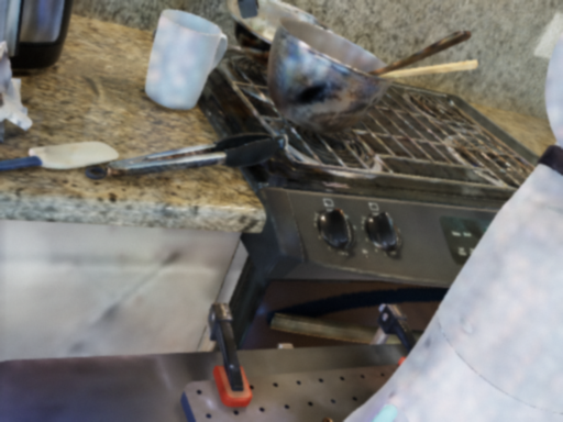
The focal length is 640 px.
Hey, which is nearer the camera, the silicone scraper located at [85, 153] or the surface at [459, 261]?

The silicone scraper located at [85, 153]

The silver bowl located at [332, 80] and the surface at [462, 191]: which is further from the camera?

The surface at [462, 191]

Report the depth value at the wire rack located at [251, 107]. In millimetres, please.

978 millimetres

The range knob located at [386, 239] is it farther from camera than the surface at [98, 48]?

Nope

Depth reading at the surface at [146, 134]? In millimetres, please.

851 millimetres

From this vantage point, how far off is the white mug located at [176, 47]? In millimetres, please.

897 millimetres

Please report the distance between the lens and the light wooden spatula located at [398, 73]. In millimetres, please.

940 millimetres

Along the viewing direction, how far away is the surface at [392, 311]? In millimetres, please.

705 millimetres

